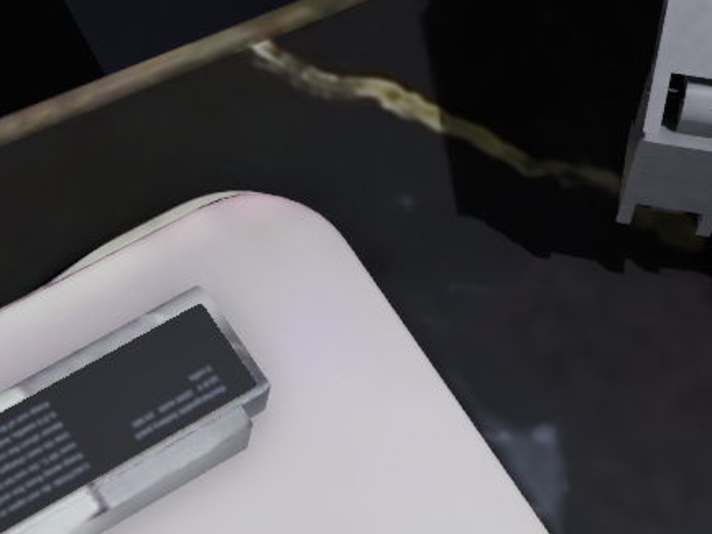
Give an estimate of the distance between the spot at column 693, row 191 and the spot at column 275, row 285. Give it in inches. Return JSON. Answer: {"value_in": 4.7}
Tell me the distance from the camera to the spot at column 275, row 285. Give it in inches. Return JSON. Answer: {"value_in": 21.3}
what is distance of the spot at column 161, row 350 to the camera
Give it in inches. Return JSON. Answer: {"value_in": 20.0}
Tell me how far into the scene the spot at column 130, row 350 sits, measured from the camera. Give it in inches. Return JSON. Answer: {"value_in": 19.9}
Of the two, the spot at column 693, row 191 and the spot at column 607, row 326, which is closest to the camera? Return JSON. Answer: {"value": "spot at column 693, row 191"}
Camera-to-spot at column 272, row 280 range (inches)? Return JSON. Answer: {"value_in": 21.3}
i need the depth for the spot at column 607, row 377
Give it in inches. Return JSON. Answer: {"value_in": 22.9}
